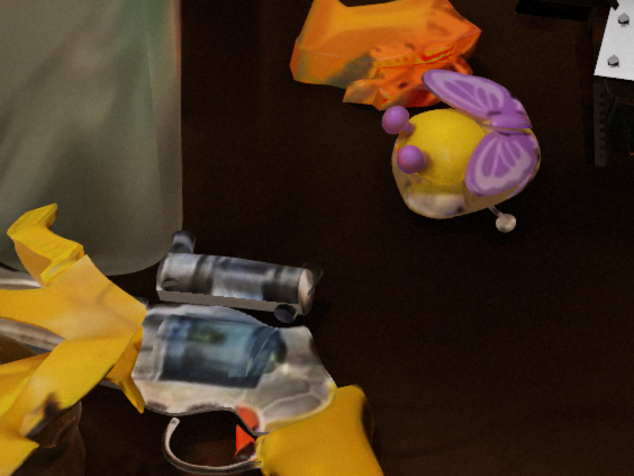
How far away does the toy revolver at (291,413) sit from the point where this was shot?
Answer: 94.6 cm.
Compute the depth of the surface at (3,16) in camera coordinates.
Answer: 95.1 cm.
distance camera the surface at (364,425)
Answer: 94.5 cm.
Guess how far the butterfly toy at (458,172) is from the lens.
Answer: 102.1 cm.
